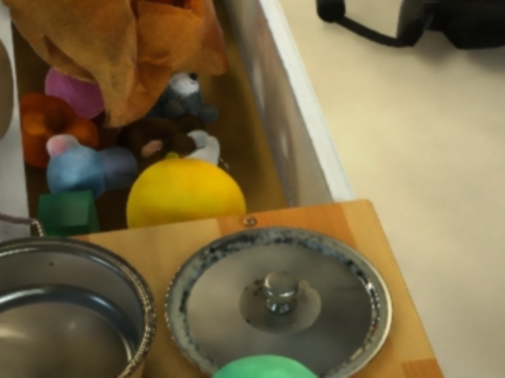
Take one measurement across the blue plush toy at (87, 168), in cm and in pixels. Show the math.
Physical span: about 5.0 cm
Edges: (49, 162), (136, 176)
Span in the image = sqrt((136 - 49)^2 + (176 - 162)^2) = 88 px
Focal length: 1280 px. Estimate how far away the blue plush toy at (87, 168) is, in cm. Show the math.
Distance from the camera = focal length * physical span / span in the image = 1280 * 5.0 / 88 = 72.7 cm
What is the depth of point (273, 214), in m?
0.618
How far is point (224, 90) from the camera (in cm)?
84.3
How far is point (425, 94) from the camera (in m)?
1.659
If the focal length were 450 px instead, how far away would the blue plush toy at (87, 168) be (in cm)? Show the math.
Distance from the camera = focal length * physical span / span in the image = 450 * 5.0 / 88 = 25.6 cm
